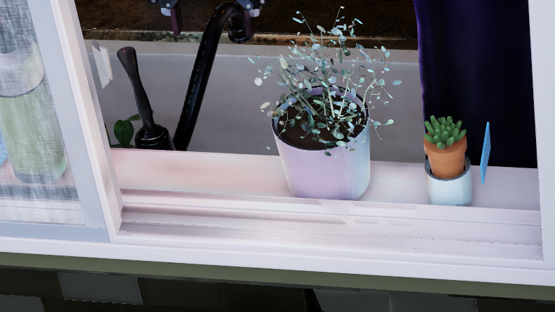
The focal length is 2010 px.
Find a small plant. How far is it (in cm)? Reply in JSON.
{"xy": [440, 172], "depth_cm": 207.1}
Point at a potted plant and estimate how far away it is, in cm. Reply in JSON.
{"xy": [314, 148], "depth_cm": 208.1}
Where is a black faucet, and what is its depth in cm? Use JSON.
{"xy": [161, 139], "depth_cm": 232.4}
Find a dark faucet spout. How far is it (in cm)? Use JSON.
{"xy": [235, 18], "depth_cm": 246.4}
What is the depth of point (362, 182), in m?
2.13
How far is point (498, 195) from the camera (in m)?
2.11
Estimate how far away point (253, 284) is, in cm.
231.2
